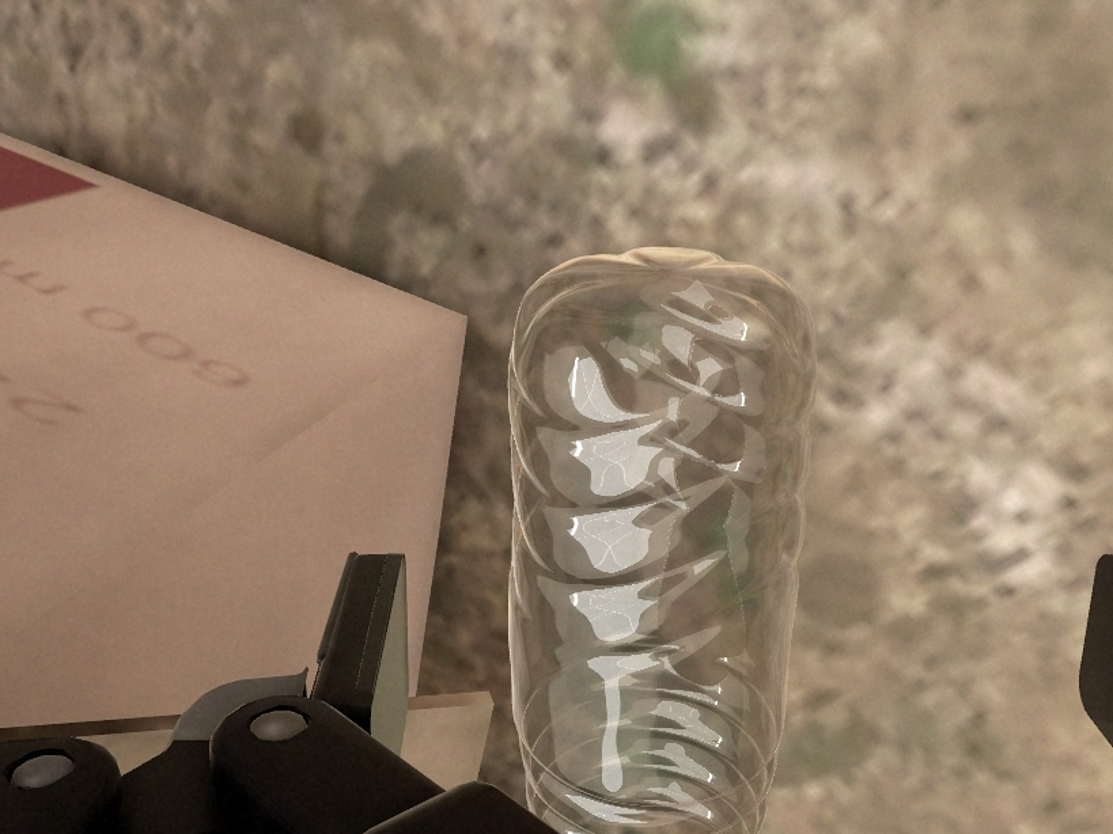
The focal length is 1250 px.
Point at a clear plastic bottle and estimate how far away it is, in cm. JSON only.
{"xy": [700, 398], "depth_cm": 23.1}
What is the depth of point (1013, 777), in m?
0.298
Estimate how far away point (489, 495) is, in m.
0.338
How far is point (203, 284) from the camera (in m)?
0.308
